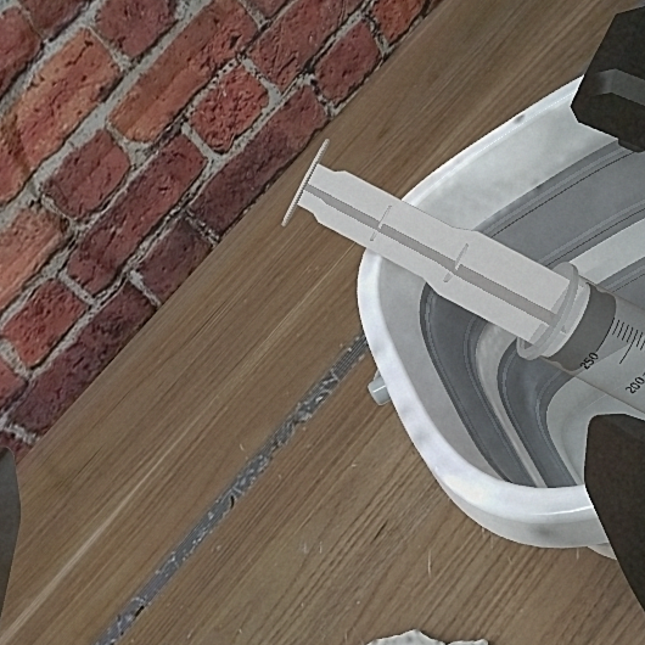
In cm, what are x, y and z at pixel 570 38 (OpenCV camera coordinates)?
(23.4, -27.0, 82.6)

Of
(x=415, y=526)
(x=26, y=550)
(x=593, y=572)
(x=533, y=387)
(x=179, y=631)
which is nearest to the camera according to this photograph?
(x=593, y=572)

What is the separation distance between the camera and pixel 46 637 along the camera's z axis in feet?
2.372

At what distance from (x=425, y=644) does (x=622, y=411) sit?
194 mm

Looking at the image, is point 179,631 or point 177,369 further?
point 177,369

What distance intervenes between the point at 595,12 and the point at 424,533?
530 millimetres

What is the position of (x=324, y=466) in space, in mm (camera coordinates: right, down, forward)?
(1, 112, 677)

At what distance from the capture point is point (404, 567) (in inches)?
23.29

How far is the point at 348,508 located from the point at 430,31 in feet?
1.862

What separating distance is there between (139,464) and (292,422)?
0.165 metres

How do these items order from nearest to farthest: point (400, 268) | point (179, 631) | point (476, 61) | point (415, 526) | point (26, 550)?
point (400, 268) → point (415, 526) → point (179, 631) → point (26, 550) → point (476, 61)

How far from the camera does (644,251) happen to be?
531 millimetres

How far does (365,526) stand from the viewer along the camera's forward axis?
0.626 meters

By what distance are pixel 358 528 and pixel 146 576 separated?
0.195m

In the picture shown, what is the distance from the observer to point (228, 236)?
0.930 metres

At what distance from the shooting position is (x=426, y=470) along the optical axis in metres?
0.628

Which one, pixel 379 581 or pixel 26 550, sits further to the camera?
pixel 26 550

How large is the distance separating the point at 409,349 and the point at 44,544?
19.59 inches

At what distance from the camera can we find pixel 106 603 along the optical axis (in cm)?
71.1

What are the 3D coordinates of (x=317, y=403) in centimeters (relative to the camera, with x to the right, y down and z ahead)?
(-0.5, 6.7, 72.0)

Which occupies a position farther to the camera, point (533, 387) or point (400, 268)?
point (533, 387)

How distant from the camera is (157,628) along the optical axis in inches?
26.32

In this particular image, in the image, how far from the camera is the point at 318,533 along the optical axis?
0.644 m
